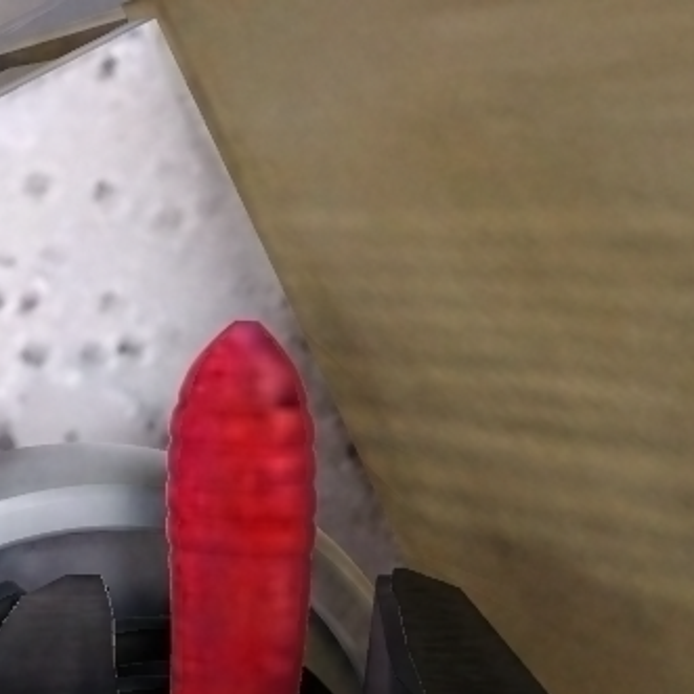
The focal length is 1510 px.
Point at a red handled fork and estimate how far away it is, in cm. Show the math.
Location: (252, 539)
Endpoints: (170, 551), (312, 554)
Span in pixels = sqrt((312 - 170)**2 + (554 - 551)**2) = 142 px
Actual span ~ 1.9 cm
Distance from the camera = focal length * actual span / span in pixels = 1510 * 1.9 / 142 = 20.2 cm
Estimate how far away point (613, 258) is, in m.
0.164
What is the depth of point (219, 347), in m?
0.207
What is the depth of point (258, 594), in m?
0.203
